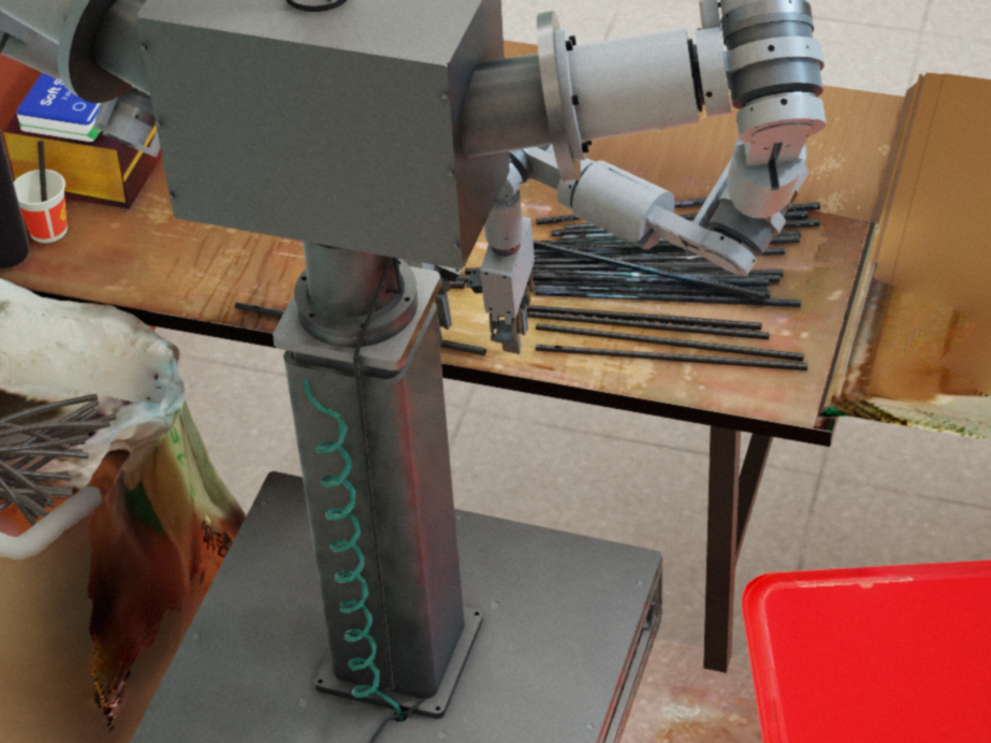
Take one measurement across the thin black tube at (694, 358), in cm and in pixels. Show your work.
Physical size: about 35.5 cm
Opposite edges: (535, 347), (807, 367)
Size in the image = sqrt((807 - 535)^2 + (367 - 347)^2) = 273 px
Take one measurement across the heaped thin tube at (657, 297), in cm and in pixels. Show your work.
Physical size: about 35.6 cm
Opposite edges: (534, 292), (800, 303)
Size in the image = sqrt((800 - 534)^2 + (303 - 292)^2) = 266 px
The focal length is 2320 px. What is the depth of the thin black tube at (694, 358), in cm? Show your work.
Distance = focal length * physical size / size in the image = 2320 * 35.5 / 273 = 301.7 cm
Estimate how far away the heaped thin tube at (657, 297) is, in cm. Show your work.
Distance = focal length * physical size / size in the image = 2320 * 35.6 / 266 = 310.5 cm
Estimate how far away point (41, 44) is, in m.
2.58
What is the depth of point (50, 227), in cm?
324.9
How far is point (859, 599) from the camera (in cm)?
309.9
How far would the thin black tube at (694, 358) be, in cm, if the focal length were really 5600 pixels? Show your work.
Distance = focal length * physical size / size in the image = 5600 * 35.5 / 273 = 728.2 cm
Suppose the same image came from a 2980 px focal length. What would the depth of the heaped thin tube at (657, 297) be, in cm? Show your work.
Distance = focal length * physical size / size in the image = 2980 * 35.6 / 266 = 398.8 cm
